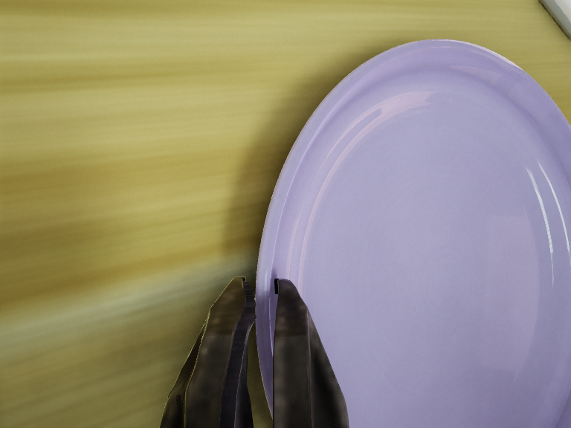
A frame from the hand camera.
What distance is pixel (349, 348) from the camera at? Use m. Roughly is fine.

0.15 m

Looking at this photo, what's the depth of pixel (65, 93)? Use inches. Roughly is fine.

5 in

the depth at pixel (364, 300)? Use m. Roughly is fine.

0.16 m

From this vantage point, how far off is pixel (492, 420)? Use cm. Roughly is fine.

19 cm

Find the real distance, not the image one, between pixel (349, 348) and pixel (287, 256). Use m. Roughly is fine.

0.05 m

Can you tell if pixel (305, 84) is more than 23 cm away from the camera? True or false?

false

